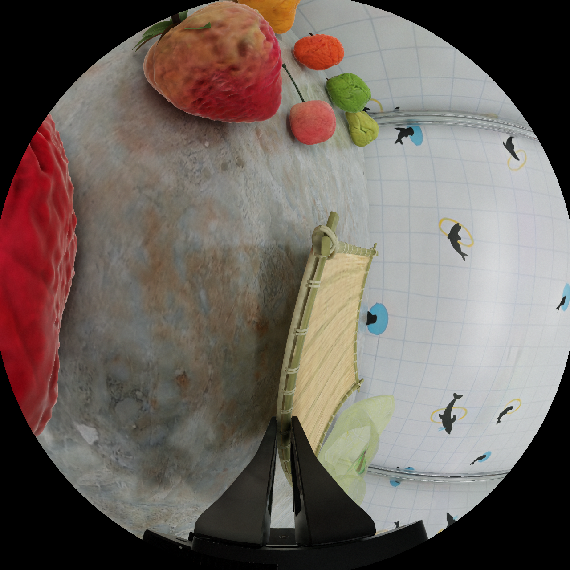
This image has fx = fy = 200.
From where the picture was taken, the yellow-green pear @ (x=365, y=127) is about 11.1 inches away.
Measured point to point, pixel (x=494, y=201) and the woven tan tray @ (x=315, y=332) are 23.2 inches apart.
In this image, the depth of the woven tan tray @ (x=315, y=332) is roughly 4.7 inches.
From the look of it, the small pinkish-red fruit @ (x=313, y=125) is 4.8 inches from the camera.
From the look of it, the green fruit @ (x=349, y=91) is 7.5 inches from the camera.
In this photo, of the red-orange fruit @ (x=311, y=60) and pixel (x=439, y=207), the one closer to the camera is the red-orange fruit @ (x=311, y=60).
